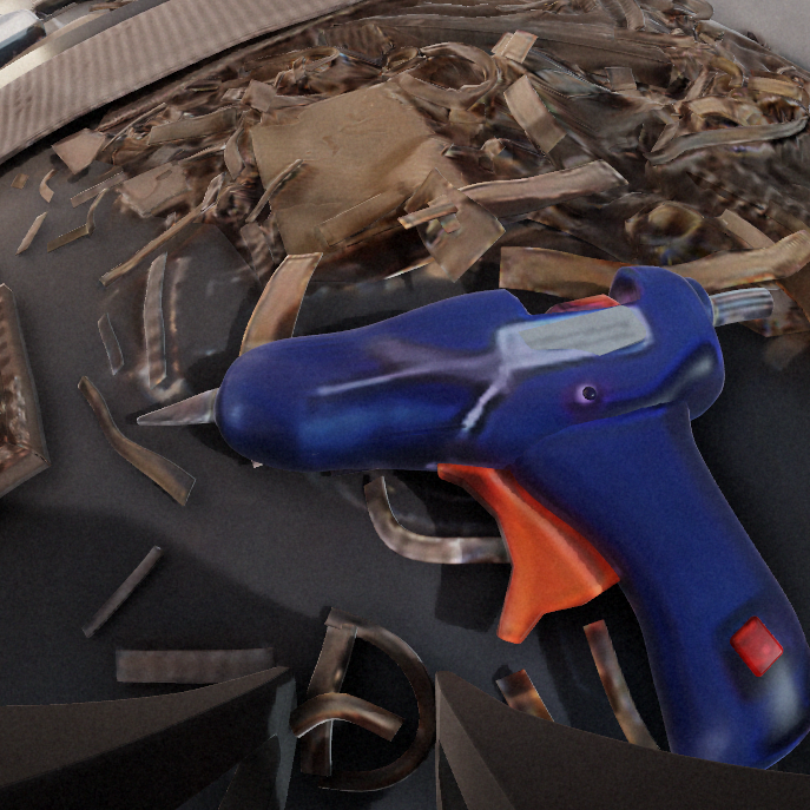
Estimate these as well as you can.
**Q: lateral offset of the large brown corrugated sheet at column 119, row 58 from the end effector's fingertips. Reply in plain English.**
From here, 12.8 cm left.

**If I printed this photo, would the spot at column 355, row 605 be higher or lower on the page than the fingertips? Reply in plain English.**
In the photo, the spot at column 355, row 605 appears higher than the fingertips.

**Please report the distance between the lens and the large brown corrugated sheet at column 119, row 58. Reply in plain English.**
19.7 cm from the camera.

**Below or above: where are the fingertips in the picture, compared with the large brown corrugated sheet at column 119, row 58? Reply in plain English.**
In the picture, the fingertips are below the large brown corrugated sheet at column 119, row 58.

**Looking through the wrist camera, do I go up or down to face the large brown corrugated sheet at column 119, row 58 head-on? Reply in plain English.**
Needs to go up.

